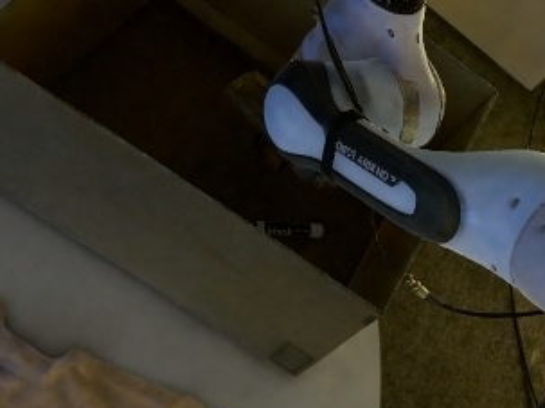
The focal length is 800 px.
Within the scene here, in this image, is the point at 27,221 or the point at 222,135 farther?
the point at 222,135

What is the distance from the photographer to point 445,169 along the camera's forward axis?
0.617 meters

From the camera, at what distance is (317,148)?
2.335 feet

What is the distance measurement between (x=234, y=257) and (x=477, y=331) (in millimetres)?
1290

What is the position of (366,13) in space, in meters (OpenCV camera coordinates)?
(0.089, -0.181, 0.754)

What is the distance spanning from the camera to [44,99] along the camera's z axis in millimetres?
786

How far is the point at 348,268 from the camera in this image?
108.4cm

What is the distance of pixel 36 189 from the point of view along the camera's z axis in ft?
3.086

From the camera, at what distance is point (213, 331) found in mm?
1011

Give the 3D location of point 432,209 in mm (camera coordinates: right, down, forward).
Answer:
(125, 4, 612)

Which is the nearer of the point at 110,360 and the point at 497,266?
the point at 497,266

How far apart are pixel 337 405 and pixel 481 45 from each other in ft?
5.384

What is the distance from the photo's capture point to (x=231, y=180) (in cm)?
109.4

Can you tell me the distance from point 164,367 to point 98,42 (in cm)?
43.9

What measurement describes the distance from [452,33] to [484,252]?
189.7cm

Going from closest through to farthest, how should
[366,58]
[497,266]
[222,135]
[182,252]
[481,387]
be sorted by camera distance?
[497,266] < [366,58] < [182,252] < [222,135] < [481,387]

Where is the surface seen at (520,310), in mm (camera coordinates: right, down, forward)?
(655, 283, 2035)

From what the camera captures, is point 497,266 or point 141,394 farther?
point 141,394

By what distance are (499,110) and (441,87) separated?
5.301 ft

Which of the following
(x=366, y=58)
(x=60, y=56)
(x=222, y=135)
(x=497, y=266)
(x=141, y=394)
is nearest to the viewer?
(x=497, y=266)

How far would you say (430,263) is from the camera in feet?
6.595

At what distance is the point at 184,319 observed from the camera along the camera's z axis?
100.7 cm

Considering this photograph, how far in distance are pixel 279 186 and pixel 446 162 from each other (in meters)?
0.502
